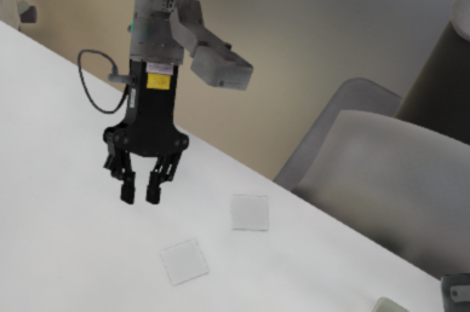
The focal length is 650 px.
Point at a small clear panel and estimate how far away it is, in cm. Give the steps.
Pixel: (179, 267)
Endpoints: (165, 269), (202, 254)
Span in pixels = sqrt((202 - 165)^2 + (269 - 254)^2) = 40 px
Actual span: about 4.9 cm
Distance = focal length * actual span / span in pixels = 650 * 4.9 / 40 = 79.6 cm
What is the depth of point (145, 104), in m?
0.662
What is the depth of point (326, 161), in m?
0.836
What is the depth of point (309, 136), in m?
1.483
